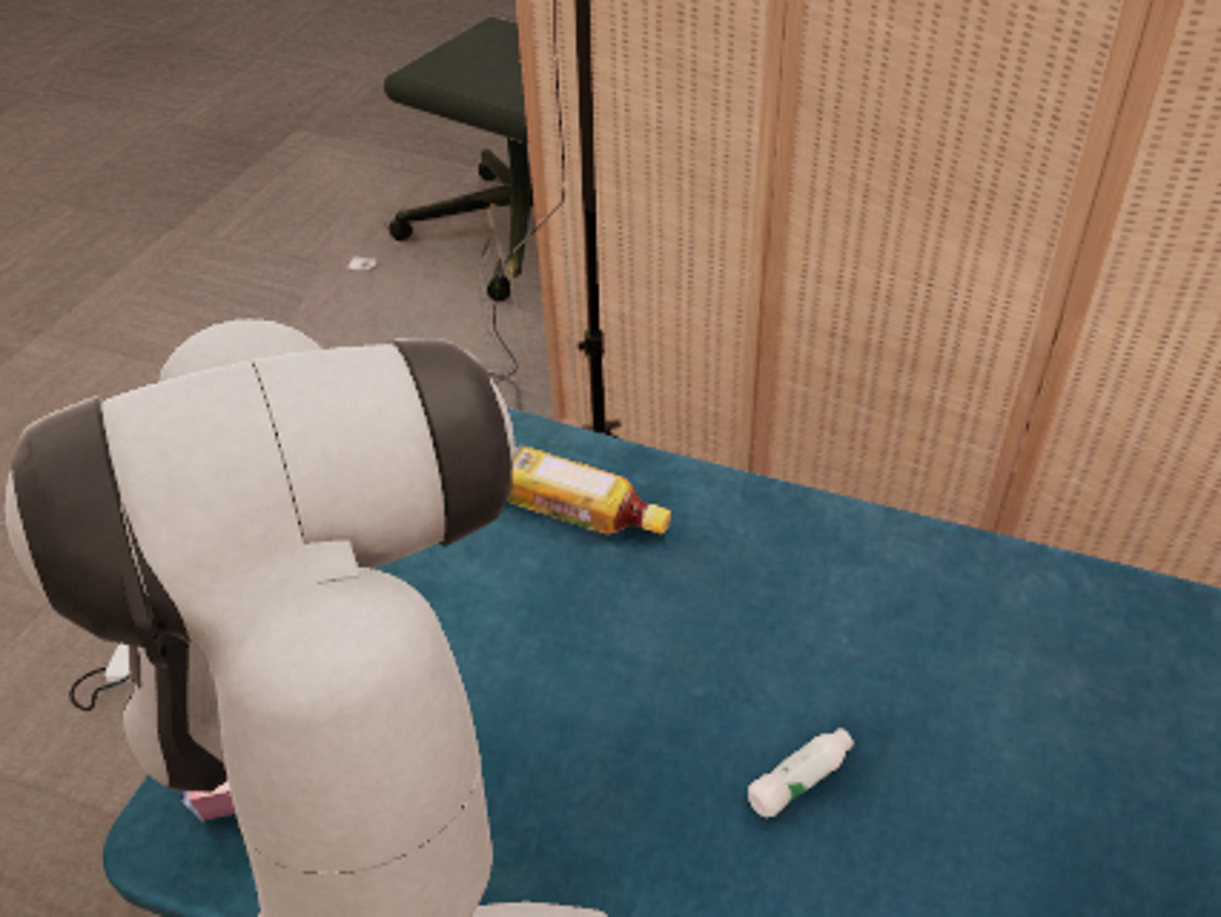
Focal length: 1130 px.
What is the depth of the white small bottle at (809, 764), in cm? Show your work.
Real span: about 11.0 cm
Opposite edges: (754, 805), (842, 741)
Apparent span = sqrt((842 - 754)^2 + (805 - 741)^2) = 109 px
Distance from the camera = focal length * real span / apparent span = 1130 * 11.0 / 109 = 114.0 cm
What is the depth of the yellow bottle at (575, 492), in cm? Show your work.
Real span: about 7.1 cm
Opposite edges: (566, 521), (585, 464)
Apparent span = sqrt((585 - 566)^2 + (521 - 464)^2) = 60 px
Distance from the camera = focal length * real span / apparent span = 1130 * 7.1 / 60 = 133.7 cm
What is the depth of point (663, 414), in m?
2.281
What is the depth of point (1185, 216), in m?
1.435
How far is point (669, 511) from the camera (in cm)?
133.9
